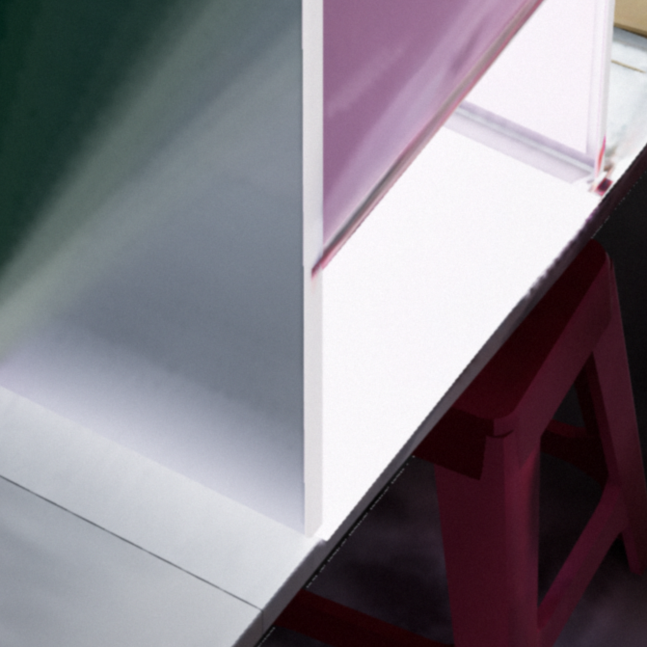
Give me the depth of the point at column 284, row 165. Report lengths in meters. Reply in plain English.
3.11 meters.
Find the depth of the large box @ column 310, row 246. Report lengths in meters. Reply in plain English.
The camera is 3.15 meters from the large box @ column 310, row 246.
I need to know which is nearer the camera, the point at column 107, row 272 or the point at column 310, row 603. Reply in plain English.
The closer one is the point at column 107, row 272.
What distance separates the red stool @ column 484, row 558 from the camera, in meters? Reply in plain English.
I'd estimate 4.00 meters.
Compute the depth of the point at column 334, row 511 in camera coordinates. Report lengths in meters. Reply in plain English.
Roughly 3.41 meters from the viewpoint.
